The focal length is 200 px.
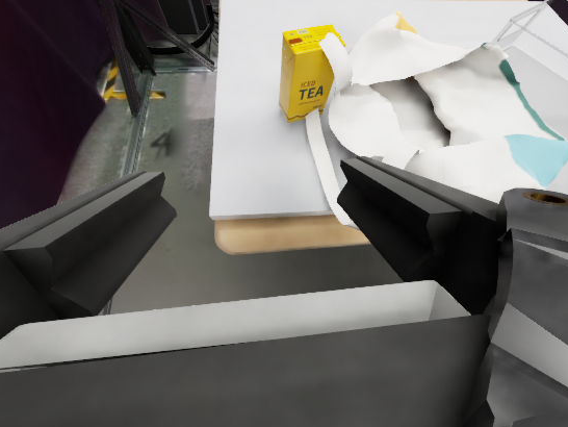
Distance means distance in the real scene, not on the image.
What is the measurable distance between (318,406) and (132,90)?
141.7 centimetres

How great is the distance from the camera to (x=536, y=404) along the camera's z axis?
12 mm

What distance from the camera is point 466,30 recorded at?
428 mm

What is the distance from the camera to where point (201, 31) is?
1348 millimetres

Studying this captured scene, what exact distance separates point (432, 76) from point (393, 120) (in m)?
0.117

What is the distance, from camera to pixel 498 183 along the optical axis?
0.693 feet

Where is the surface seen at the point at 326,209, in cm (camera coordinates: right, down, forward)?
(5.6, -0.7, 27.0)

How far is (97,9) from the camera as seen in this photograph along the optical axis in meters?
1.053

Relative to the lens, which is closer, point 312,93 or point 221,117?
point 312,93

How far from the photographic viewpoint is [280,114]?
0.319 m

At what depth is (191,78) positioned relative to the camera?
119.5 centimetres

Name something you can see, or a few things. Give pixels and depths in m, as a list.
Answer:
- yellow drink carton (302,57): 0.218 m

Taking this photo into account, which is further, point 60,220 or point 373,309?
point 60,220

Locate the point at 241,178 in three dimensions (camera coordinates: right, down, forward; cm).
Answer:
(-6.1, -5.2, 27.7)

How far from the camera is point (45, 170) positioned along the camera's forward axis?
0.837 meters

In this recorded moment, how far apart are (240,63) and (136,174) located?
379 mm

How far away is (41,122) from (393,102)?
134.7cm

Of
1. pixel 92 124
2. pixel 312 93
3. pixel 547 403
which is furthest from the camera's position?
pixel 92 124
